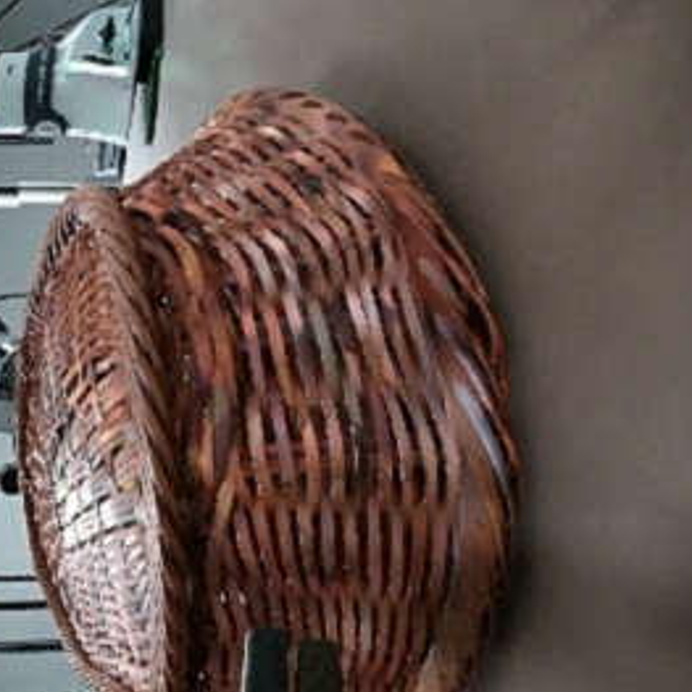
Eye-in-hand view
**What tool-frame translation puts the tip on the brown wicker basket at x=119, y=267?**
3.8 centimetres left, 6.9 centimetres up and 4.4 centimetres forward.

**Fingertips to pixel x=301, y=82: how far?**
22.6 centimetres.

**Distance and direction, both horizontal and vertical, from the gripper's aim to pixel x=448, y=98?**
4.1 centimetres right and 11.3 centimetres up.

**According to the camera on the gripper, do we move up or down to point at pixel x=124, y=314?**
Up.

